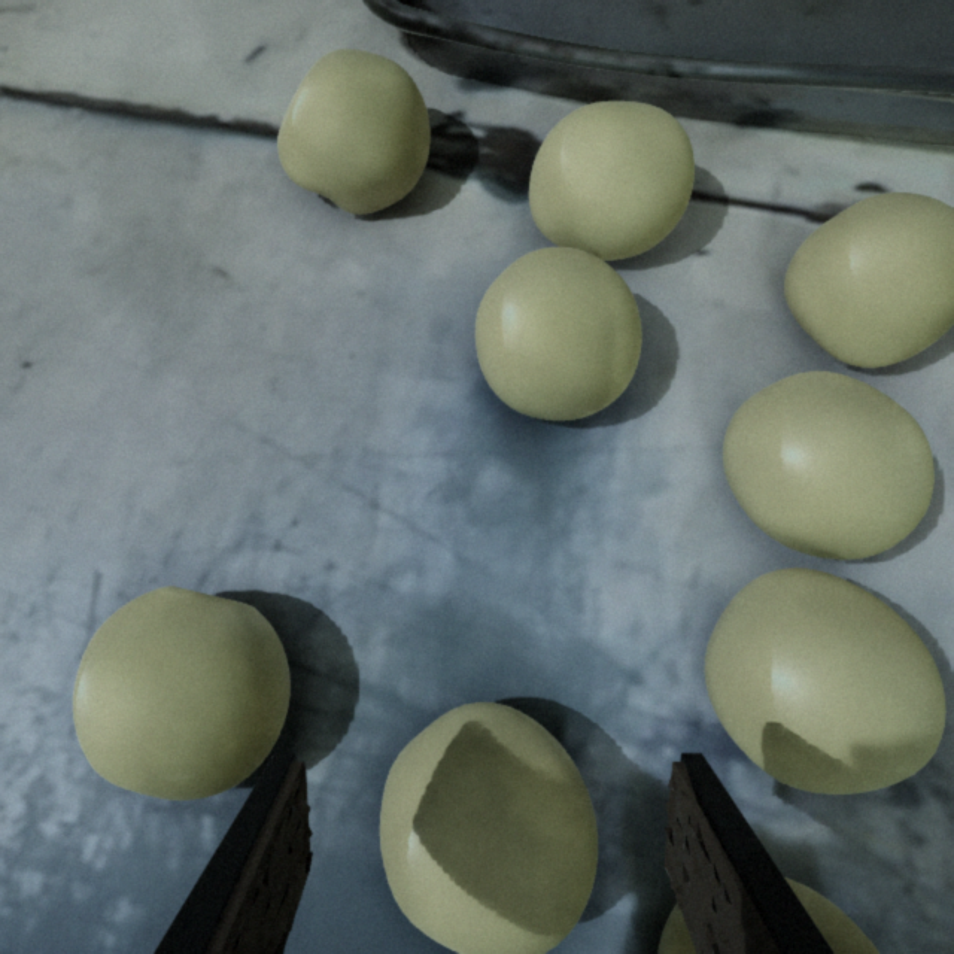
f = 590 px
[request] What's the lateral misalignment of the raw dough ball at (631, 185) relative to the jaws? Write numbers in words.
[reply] Fifty-one millimetres to the right
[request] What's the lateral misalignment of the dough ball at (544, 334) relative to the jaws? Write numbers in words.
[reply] Nineteen millimetres to the right
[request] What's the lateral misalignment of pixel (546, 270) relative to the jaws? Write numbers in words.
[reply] Twenty millimetres to the right
